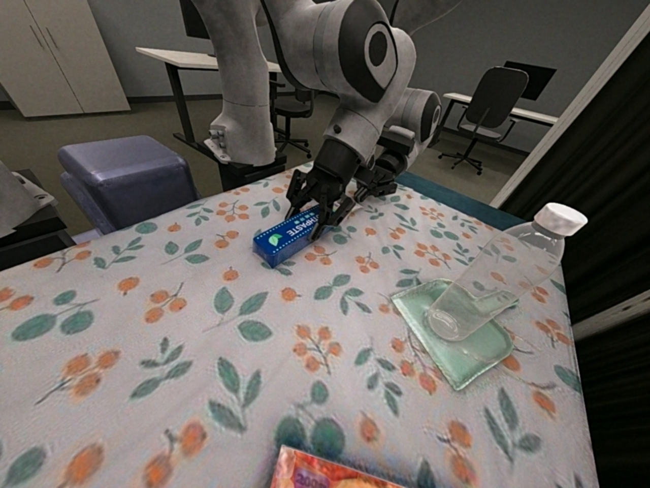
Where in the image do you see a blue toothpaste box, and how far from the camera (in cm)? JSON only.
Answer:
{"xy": [289, 230], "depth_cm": 37.7}

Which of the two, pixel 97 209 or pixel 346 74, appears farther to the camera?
pixel 97 209

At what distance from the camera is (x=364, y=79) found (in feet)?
0.909

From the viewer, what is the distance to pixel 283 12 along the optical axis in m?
0.289

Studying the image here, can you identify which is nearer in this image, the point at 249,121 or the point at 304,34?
the point at 304,34

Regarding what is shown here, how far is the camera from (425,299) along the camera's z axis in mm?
361

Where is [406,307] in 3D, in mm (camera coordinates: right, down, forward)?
(130, 102, 342)

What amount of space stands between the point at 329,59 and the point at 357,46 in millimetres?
36

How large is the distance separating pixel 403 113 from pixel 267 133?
1.164 ft

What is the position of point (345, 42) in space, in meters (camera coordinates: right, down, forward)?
(0.024, -0.234, 0.249)

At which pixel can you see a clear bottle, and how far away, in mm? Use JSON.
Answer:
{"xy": [519, 246], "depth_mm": 200}

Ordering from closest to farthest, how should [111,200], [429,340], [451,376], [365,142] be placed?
[451,376], [429,340], [365,142], [111,200]

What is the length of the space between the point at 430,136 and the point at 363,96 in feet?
1.379

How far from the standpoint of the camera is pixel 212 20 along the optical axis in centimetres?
38.6

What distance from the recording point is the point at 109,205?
0.468 m

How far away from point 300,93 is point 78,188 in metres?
2.015

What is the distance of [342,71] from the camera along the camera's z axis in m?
0.270

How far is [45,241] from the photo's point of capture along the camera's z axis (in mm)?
344

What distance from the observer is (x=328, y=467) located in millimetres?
177
